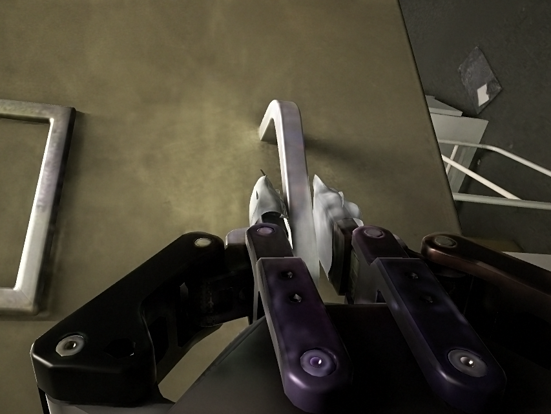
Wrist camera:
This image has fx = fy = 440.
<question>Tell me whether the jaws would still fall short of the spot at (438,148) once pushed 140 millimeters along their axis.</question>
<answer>No</answer>
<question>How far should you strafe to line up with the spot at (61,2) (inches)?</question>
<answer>4.2 inches left</answer>
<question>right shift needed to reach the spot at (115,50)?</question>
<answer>No</answer>
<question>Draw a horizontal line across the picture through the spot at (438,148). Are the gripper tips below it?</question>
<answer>Yes</answer>
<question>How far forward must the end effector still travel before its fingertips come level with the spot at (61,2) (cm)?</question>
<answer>Approx. 8.7 centimeters</answer>
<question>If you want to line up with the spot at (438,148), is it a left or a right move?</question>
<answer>Right</answer>
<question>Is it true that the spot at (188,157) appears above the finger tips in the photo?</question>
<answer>Yes</answer>
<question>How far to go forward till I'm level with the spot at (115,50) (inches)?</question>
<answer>Approx. 2.8 inches</answer>
